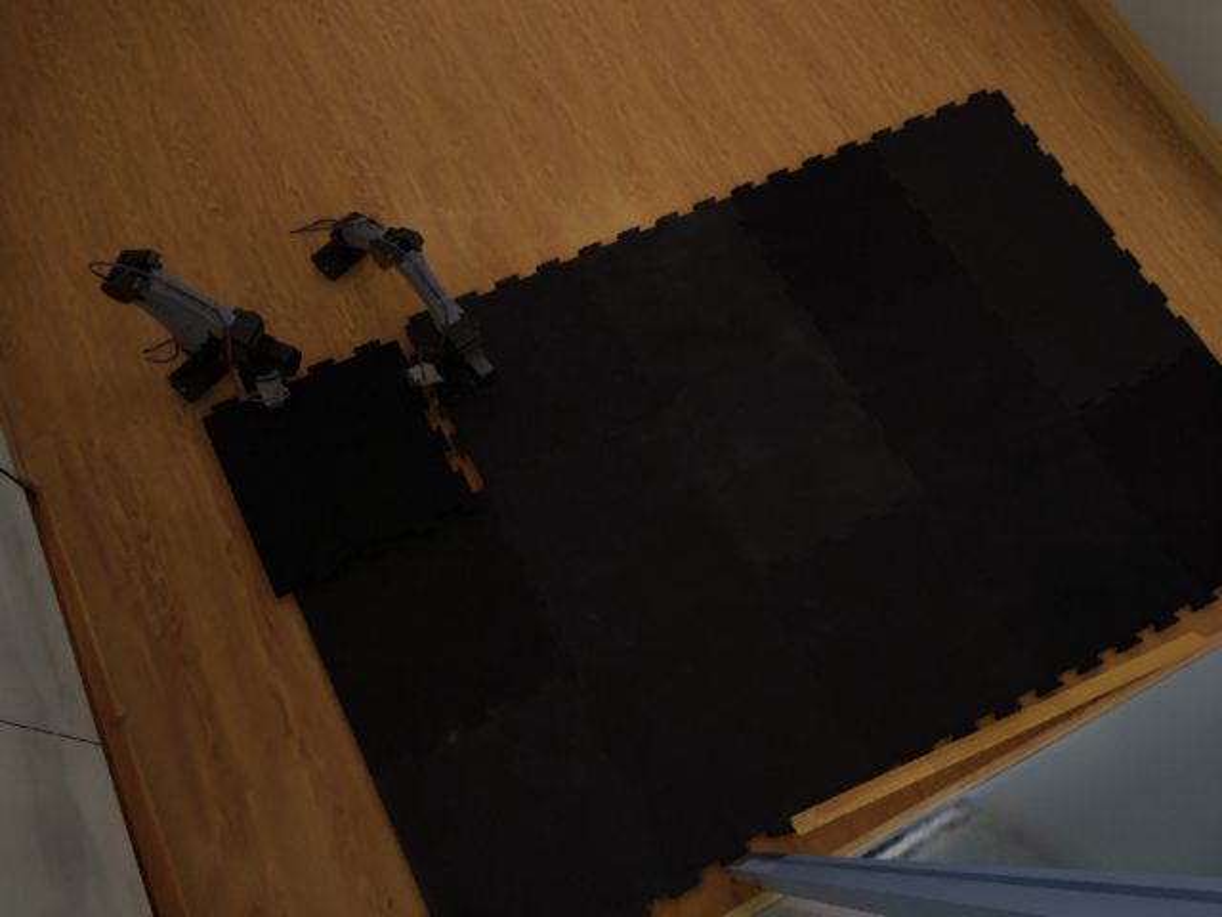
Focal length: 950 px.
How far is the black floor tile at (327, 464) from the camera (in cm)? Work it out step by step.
Actual size ≈ 46.8 cm
Edge pixels: (237, 506), (427, 418)
Size in pixels = √((427 − 237)² + (506 − 418)²) = 209 px
Distance = focal length × actual size / size in pixels = 950 × 46.8 / 209 = 212.7 cm
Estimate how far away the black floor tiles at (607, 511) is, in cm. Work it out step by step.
Actual size ≈ 48.0 cm
Edge pixels: (574, 447), (668, 626)
Size in pixels = √((668 − 574)² + (626 − 447)²) = 202 px
Distance = focal length × actual size / size in pixels = 950 × 48.0 / 202 = 225.7 cm
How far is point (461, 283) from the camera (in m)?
2.455
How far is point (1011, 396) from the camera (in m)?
2.467
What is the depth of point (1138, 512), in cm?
237.8
